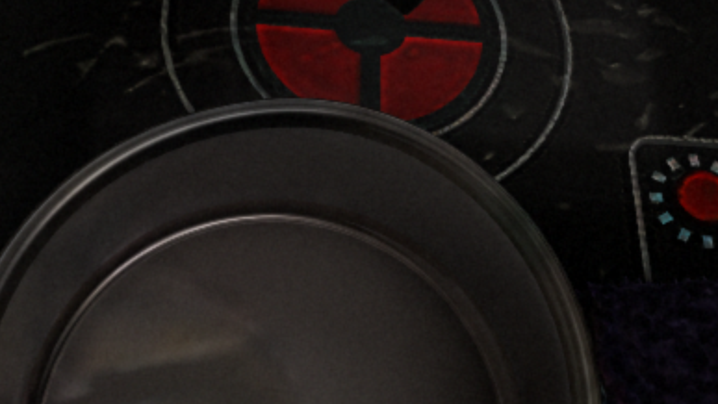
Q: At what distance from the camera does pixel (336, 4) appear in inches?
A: 7.9 inches
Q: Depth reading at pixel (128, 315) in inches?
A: 6.3 inches
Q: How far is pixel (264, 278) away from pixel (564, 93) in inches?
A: 3.2 inches
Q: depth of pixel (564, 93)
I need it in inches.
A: 7.8 inches
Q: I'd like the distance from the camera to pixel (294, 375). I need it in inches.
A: 6.3 inches
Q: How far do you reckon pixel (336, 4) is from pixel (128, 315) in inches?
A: 3.4 inches
